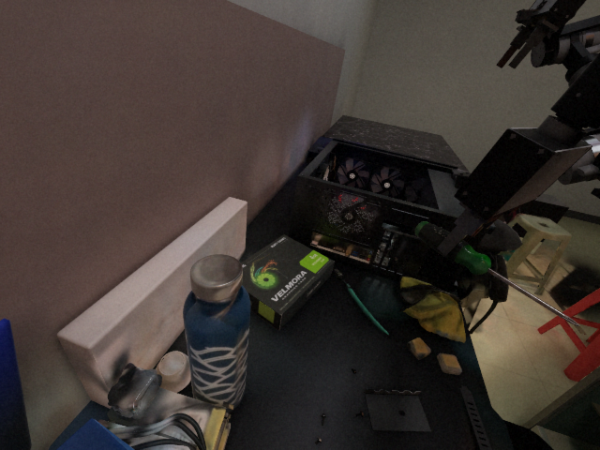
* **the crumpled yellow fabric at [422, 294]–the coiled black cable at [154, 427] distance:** 550 millimetres
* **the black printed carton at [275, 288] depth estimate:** 543 millimetres
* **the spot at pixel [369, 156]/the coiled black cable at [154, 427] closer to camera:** the coiled black cable at [154, 427]
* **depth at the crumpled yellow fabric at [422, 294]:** 621 millimetres
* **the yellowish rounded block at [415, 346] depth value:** 514 millimetres
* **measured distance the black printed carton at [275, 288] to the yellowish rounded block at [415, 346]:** 290 millimetres
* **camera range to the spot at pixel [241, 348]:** 322 millimetres
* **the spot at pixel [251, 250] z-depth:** 703 millimetres
